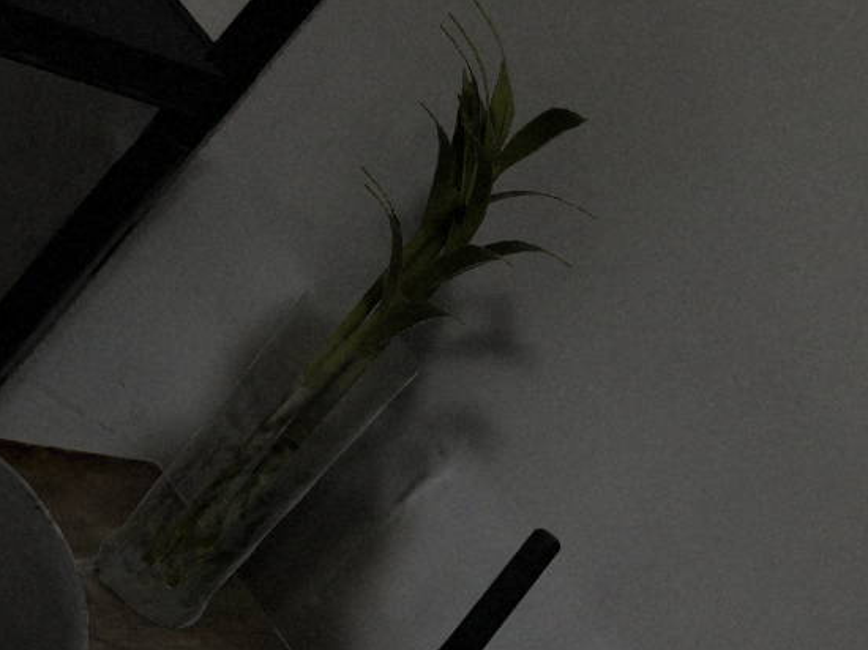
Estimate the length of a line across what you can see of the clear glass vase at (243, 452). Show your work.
Actual span ~ 7.2 cm
Edges: (206, 419), (298, 501)
Apparent span = sqrt((298 - 206)**2 + (501 - 419)**2) = 123 px
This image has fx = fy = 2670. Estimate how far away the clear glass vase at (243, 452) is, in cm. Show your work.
Distance from the camera = focal length * actual span / apparent span = 2670 * 7.2 / 123 = 156.3 cm
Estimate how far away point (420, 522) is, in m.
1.639
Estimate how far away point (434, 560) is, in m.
1.631
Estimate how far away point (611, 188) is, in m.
1.586
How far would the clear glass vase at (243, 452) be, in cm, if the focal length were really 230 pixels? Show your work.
Distance from the camera = focal length * actual span / apparent span = 230 * 7.2 / 123 = 13.5 cm
